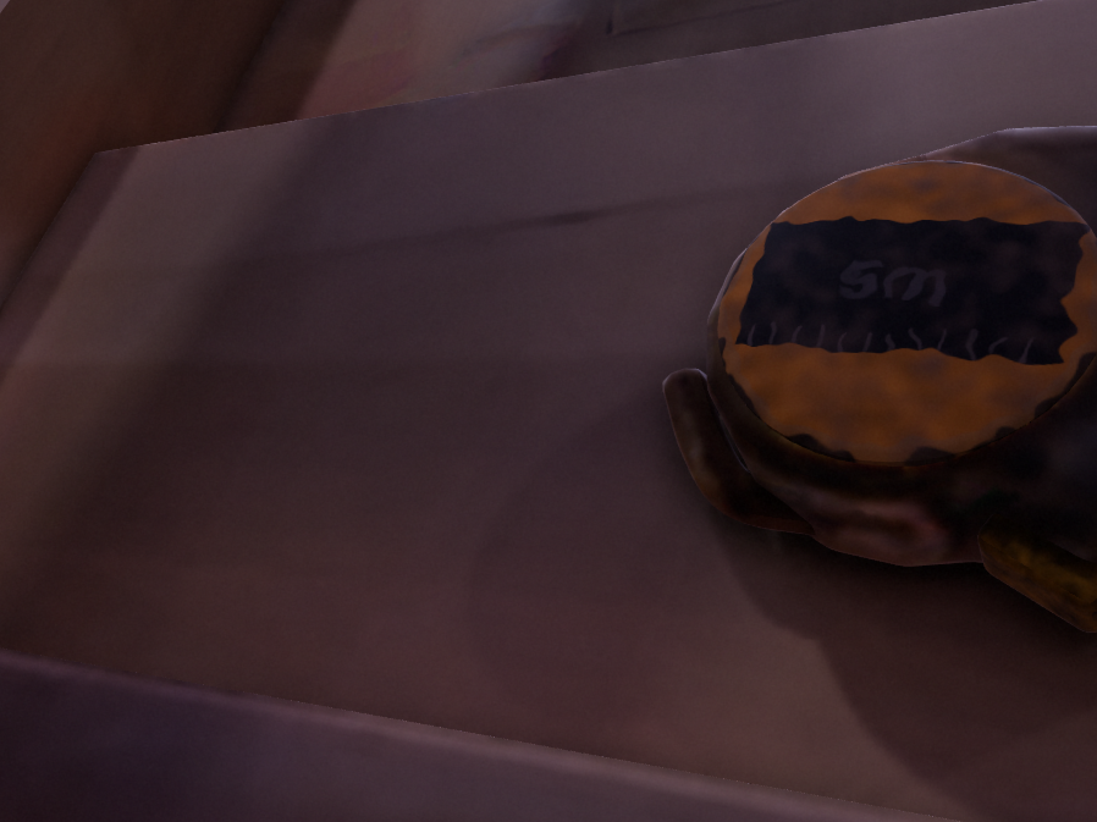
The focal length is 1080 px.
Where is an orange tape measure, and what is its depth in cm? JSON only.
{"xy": [920, 373], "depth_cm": 13.0}
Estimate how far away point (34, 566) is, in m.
0.223
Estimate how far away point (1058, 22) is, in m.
0.191
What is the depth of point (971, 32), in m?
0.198
